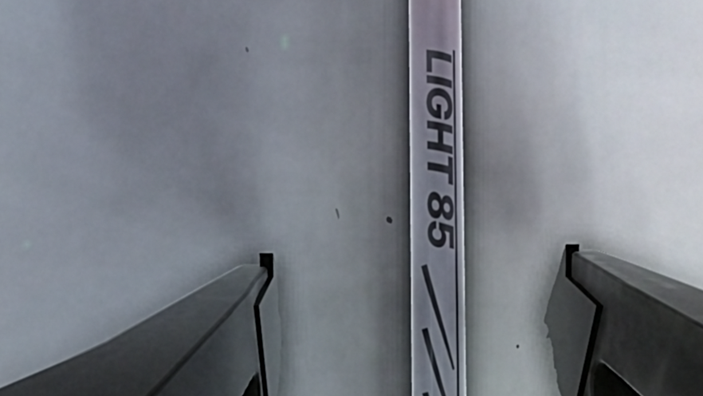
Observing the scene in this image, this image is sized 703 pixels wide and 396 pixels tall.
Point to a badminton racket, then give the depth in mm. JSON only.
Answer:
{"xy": [445, 232], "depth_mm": 78}

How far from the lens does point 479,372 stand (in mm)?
91

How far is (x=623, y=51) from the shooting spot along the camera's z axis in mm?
95

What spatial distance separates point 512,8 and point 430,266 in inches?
1.75

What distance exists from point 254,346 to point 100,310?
39 millimetres

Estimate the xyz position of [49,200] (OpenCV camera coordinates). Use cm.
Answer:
(-4.6, 0.0, 9.5)

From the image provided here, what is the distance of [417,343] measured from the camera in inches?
3.09

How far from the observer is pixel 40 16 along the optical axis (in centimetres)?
9.8

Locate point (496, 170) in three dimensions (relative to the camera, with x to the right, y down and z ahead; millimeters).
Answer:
(22, -4, 94)

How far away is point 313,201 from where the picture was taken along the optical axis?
9.4 cm

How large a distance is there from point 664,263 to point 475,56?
0.139 ft

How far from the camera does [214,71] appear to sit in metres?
0.096

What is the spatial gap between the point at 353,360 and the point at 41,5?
73 mm

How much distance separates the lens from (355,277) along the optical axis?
3.66 inches

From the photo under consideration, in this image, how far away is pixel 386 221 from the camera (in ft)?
0.307
